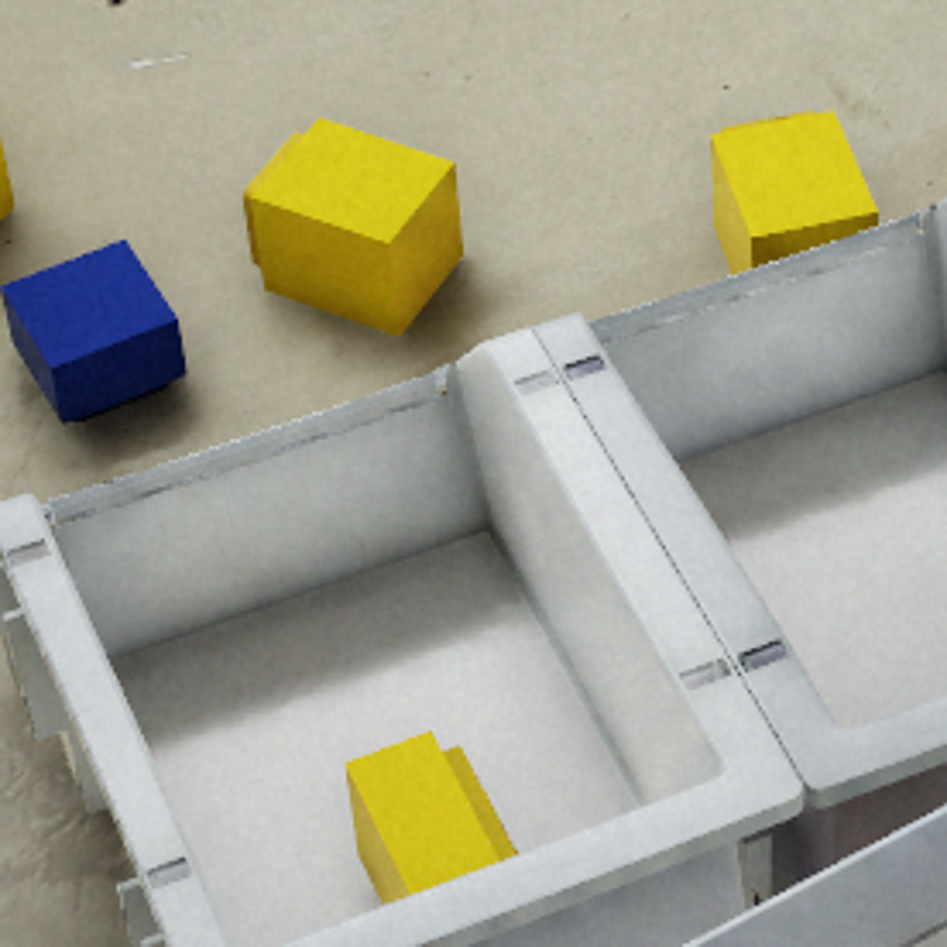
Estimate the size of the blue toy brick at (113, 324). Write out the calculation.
Actual size ≈ 3.7 cm
Opposite edges: (24, 361), (167, 303)
Apparent size = sqrt((167 - 24)^2 + (361 - 303)^2) = 154 px
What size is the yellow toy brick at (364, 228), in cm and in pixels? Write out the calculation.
Actual size ≈ 5.7 cm
Opposite edges: (244, 188), (459, 260)
Apparent size = sqrt((459 - 244)^2 + (260 - 188)^2) = 227 px
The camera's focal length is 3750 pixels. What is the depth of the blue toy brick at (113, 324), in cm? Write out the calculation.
Distance from the camera = focal length * actual size / apparent size = 3750 * 3.7 / 154 = 90.1 cm
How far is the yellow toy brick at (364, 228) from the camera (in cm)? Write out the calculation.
Distance from the camera = focal length * actual size / apparent size = 3750 * 5.7 / 227 = 94.2 cm
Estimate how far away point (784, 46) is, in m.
1.00
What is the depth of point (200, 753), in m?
0.82
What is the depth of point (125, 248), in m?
0.91
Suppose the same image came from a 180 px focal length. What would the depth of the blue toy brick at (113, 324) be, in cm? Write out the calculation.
Distance from the camera = focal length * actual size / apparent size = 180 * 3.7 / 154 = 4.3 cm
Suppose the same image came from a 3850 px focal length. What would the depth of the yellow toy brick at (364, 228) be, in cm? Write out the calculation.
Distance from the camera = focal length * actual size / apparent size = 3850 * 5.7 / 227 = 96.7 cm
